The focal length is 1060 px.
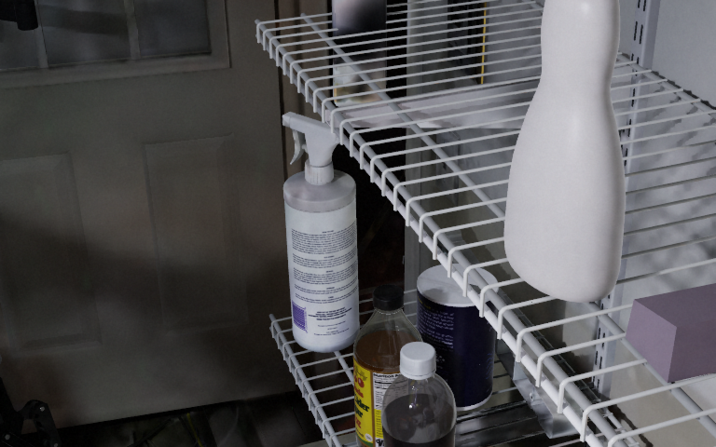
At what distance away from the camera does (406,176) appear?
167.8 cm

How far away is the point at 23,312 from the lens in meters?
2.530

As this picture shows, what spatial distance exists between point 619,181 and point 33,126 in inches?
75.27

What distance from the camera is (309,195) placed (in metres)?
1.153

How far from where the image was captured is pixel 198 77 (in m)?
2.349

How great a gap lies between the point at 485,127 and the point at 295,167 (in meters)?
1.592

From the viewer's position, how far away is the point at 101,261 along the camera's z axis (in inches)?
98.89

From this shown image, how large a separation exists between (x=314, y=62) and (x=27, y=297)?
2.880 feet

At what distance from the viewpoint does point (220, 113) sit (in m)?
2.402

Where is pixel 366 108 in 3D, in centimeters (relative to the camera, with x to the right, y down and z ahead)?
(0.8, -10.2, 94.1)

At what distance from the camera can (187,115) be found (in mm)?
2386

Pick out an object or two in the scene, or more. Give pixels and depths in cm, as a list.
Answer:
- white large spray bottle (309, 260): 118.3 cm

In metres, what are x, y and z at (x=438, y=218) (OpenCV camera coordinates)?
(0.121, -0.008, 1.591)

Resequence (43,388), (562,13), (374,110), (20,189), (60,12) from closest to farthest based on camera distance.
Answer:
(562,13) → (374,110) → (60,12) → (20,189) → (43,388)

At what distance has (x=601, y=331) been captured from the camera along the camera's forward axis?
116.1 centimetres

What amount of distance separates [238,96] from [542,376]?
1.857 m

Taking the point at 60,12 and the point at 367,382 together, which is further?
the point at 60,12

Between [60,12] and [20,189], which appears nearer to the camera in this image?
[60,12]
